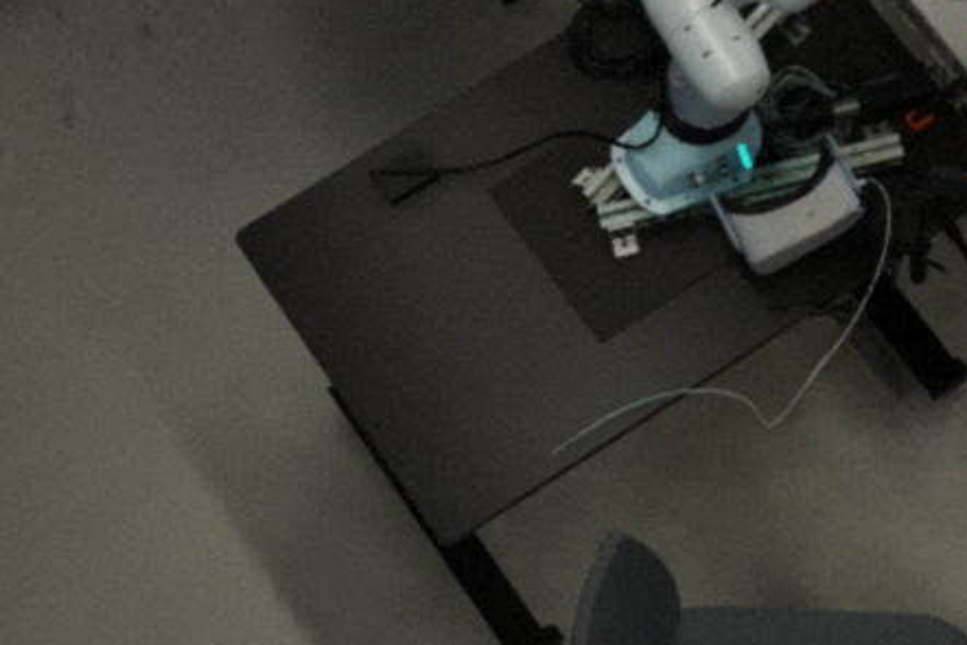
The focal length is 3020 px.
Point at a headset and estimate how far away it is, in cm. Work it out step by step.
Location: (819, 217)
Endpoints: (728, 239), (853, 177)
Span in pixels = √((853 - 728)² + (239 - 177)²) = 140 px
Physical span ≈ 19.9 cm
Depth = focal length × physical span / span in pixels = 3020 × 19.9 / 140 = 429.3 cm
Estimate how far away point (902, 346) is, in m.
5.100
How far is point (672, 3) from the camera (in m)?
4.096
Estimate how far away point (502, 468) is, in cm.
434.4
